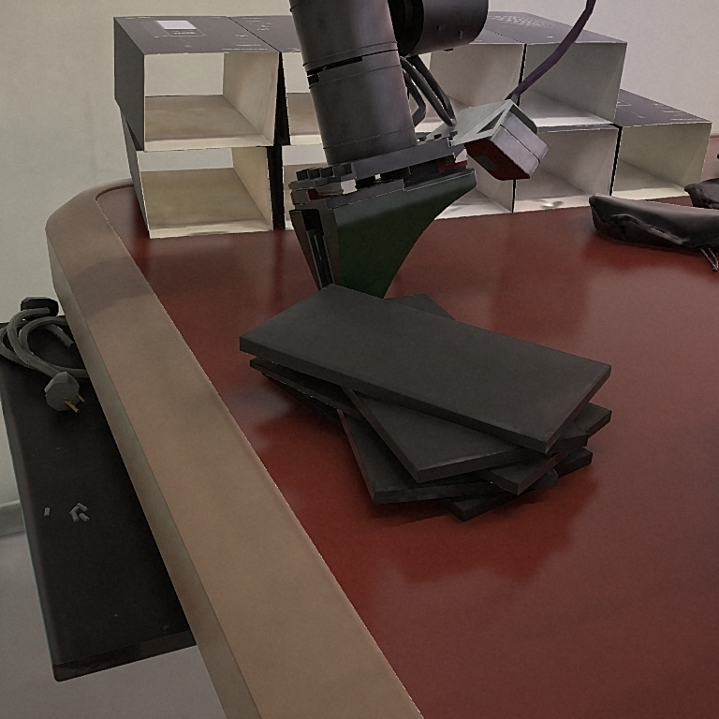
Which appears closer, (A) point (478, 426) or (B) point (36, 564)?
(A) point (478, 426)

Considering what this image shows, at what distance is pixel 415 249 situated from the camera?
29.49 inches

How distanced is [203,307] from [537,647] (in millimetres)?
355

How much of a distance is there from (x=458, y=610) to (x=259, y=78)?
521 mm

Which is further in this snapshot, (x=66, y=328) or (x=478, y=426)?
(x=66, y=328)

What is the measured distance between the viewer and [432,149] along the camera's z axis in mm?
555

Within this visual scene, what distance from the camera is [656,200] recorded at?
89.4 centimetres

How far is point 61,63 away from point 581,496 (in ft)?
3.892

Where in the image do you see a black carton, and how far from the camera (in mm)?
[173,117], 802 mm

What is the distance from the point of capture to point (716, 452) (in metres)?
0.490

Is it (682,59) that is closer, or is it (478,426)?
(478,426)

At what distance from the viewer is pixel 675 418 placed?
52.0cm

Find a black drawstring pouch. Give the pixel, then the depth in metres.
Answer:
(651, 218), 0.774 metres

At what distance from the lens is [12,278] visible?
1480mm

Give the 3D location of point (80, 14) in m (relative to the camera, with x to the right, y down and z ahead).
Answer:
(-0.405, -0.500, 1.361)

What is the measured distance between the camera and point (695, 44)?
187.7 centimetres

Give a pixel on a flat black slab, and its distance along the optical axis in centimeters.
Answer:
(348, 344), 48.5 centimeters

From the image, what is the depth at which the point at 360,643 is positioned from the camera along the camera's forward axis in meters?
0.353

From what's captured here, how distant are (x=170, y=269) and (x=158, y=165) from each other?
2.849 feet

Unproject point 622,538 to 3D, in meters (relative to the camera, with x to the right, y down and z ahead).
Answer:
(0.118, 0.080, 0.421)
